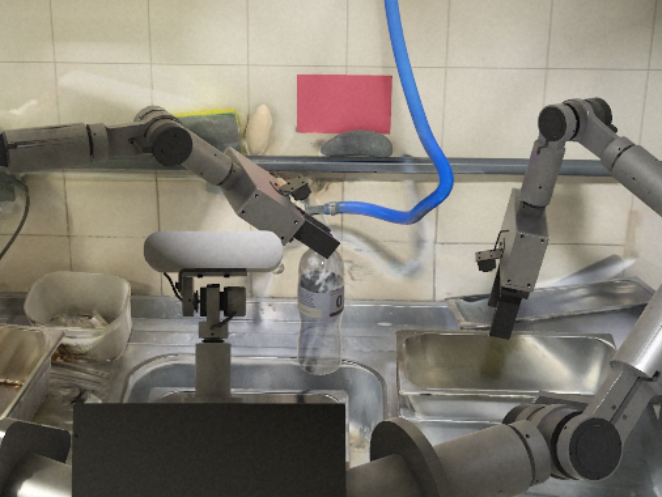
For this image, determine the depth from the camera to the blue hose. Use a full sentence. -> The distance between the lens and the blue hose is 6.6 feet.
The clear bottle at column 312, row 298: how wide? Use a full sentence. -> The estimated width of the clear bottle at column 312, row 298 is 0.2 feet.
